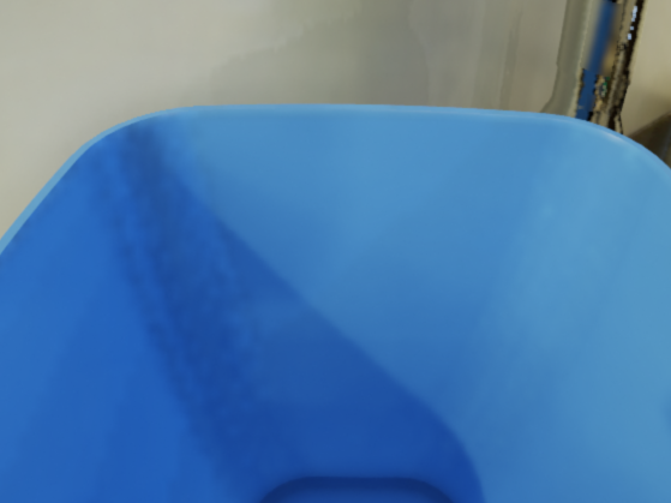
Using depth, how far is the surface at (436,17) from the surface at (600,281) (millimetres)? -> 110
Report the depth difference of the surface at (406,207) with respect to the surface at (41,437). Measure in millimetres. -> 30
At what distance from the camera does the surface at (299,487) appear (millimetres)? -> 125
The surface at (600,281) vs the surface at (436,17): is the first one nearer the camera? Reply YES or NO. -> YES.
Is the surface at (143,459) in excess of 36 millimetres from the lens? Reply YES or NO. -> YES.
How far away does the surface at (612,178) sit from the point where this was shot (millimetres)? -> 62
